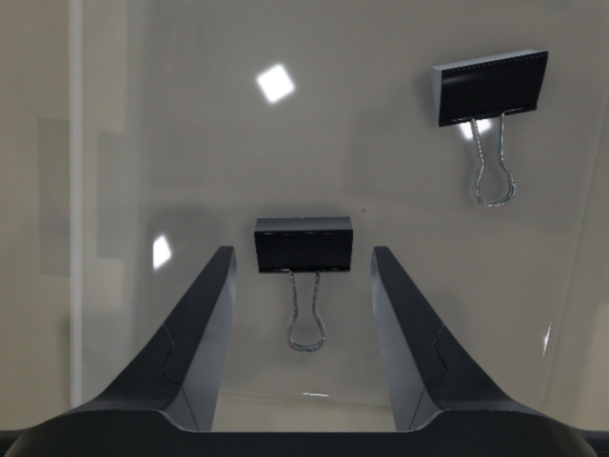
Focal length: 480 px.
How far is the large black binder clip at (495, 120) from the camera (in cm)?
15.6
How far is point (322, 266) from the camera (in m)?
0.165
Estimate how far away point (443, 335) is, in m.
0.111
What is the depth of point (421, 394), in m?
0.104
